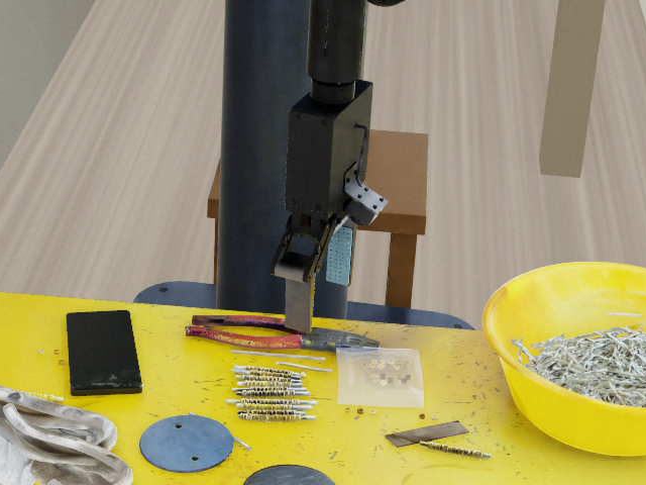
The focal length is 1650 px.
Query: So which is further, pixel (401, 300) or the black phone near (93, 345)?
1. pixel (401, 300)
2. the black phone near (93, 345)
Result: 1
Query: So which is further, the blue-grey disc near (200, 442) or pixel (251, 204)?
1. the blue-grey disc near (200, 442)
2. pixel (251, 204)
Result: 2
Query: What's the depth of pixel (259, 269) in this frame?
1. 277cm
2. 410cm
3. 187cm
Result: 3
